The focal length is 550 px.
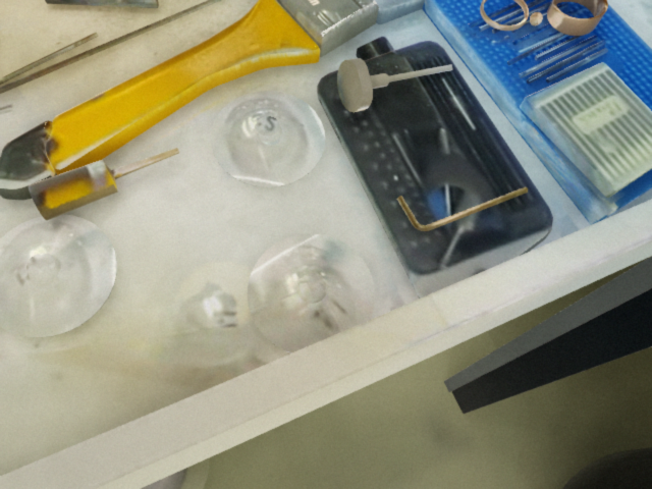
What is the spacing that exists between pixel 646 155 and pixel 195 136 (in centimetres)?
19.0

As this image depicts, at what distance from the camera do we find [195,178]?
9.17 inches

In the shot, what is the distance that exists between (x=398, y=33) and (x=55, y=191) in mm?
174

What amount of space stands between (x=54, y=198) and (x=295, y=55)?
0.121 m

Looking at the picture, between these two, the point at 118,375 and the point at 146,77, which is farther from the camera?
the point at 146,77

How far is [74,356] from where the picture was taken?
0.659 ft

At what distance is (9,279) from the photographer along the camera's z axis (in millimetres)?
205

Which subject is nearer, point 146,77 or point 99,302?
point 99,302

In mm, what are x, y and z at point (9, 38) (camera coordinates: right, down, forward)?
(-146, -95, 254)

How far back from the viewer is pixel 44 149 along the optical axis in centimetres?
22.4

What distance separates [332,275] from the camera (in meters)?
0.215

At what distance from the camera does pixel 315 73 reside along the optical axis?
259 millimetres

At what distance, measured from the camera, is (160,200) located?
0.228 m

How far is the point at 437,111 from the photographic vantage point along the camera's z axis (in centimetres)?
24.8

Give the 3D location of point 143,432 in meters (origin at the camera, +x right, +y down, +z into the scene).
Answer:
(-0.054, 0.056, 0.164)

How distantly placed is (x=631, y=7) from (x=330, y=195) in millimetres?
198

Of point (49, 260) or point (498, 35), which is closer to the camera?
point (49, 260)
